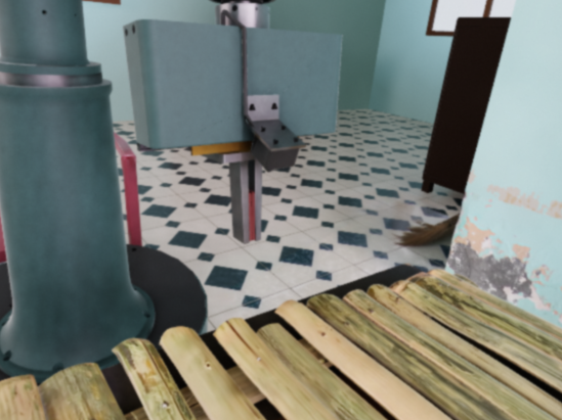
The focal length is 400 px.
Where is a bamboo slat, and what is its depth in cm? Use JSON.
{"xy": [181, 342], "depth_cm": 29.5}
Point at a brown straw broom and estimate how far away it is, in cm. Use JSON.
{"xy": [417, 234], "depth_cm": 171.1}
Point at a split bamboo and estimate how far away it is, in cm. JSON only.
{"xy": [434, 360], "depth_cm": 30.4}
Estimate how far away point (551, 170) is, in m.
0.92
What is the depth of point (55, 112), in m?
0.49
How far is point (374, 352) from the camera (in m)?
0.31
